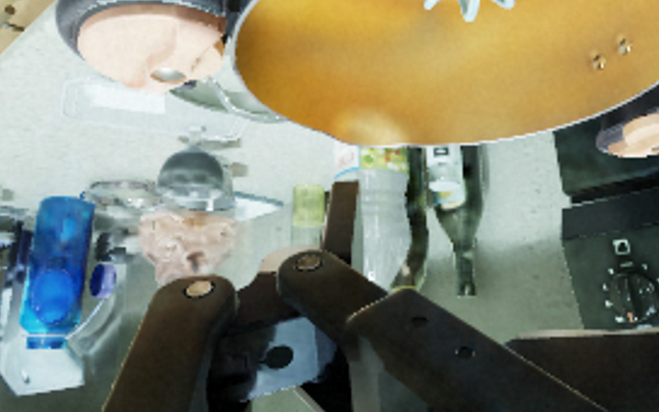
Which is nearer to us in this shot, pixel (427, 318) or pixel (296, 3)?
(a) pixel (296, 3) (b) pixel (427, 318)
b
the depth at pixel (403, 52)?
(a) 821 mm (b) 1654 mm (c) 202 mm (d) 408 mm
d
What's the spatial distance between pixel (316, 13) and pixel (328, 49)?
(a) 40 mm (b) 25 mm
b
What's the depth of pixel (316, 13) in this frame?
(a) 383 mm (b) 606 mm
a
pixel (558, 6) further from lens than pixel (585, 166)
(a) No (b) Yes
a
What's the distance to pixel (328, 49) from the camera position?
(a) 1445 mm (b) 2802 mm (c) 384 mm (d) 745 mm
c
how far is pixel (296, 3) from pixel (558, 6) in real life
(a) 172 mm (b) 57 mm (c) 99 mm
a
